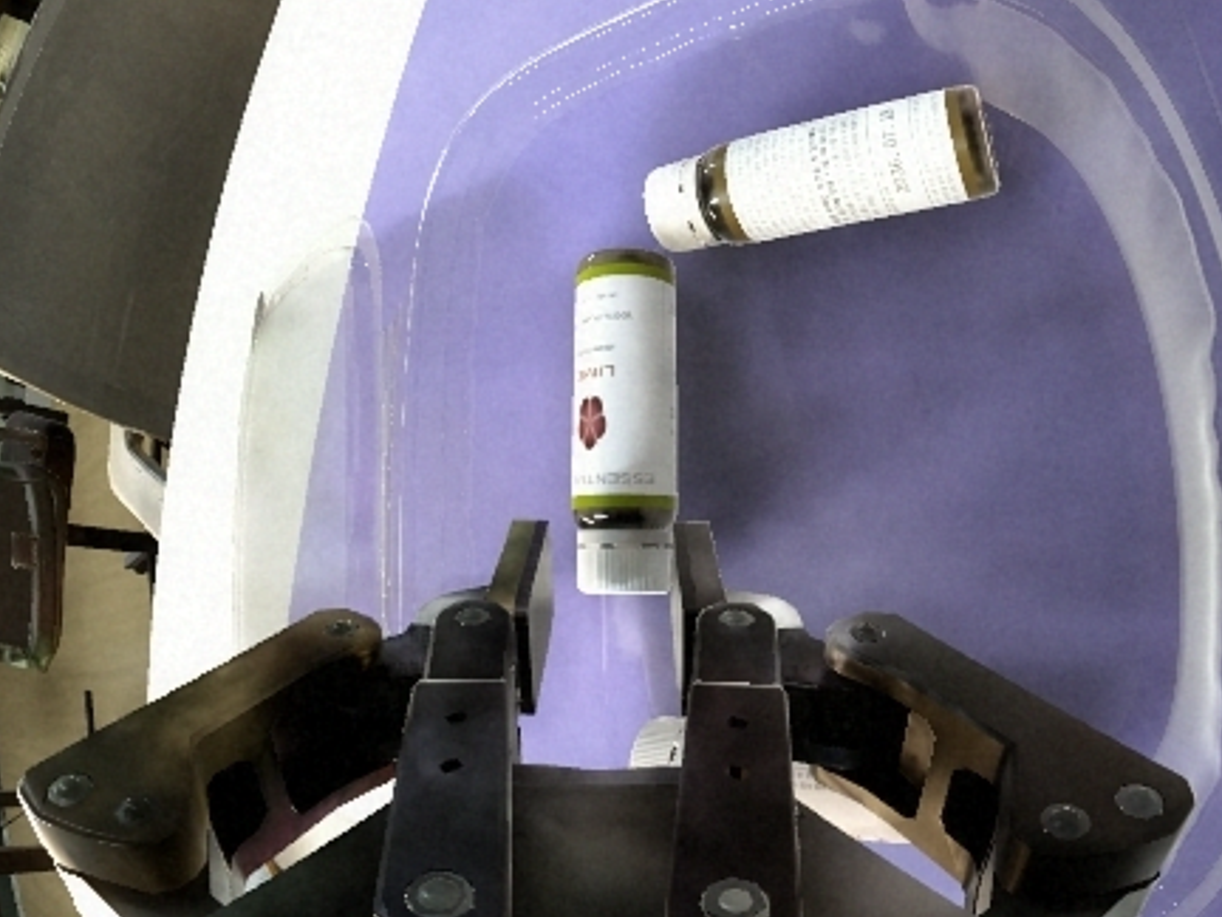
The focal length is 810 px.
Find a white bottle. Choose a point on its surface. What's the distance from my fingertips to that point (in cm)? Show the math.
Where the fingertips would meet: at (612, 564), depth ≈ 15.9 cm
White bottle: at (629, 408), depth ≈ 17.4 cm
Ahead = object depth − fingertip depth = 17.4 − 15.9 = 1.5 cm
Right of the fingertips ≈ 0.3 cm
Down from the fingertips ≈ -3.1 cm
Distance = √(ahead² + right² + down²) = √(1.5² + 0.3² + (-3.1)²) = 3.5 cm
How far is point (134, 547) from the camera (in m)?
1.492
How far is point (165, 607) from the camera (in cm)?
32.0
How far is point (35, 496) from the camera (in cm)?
110.1
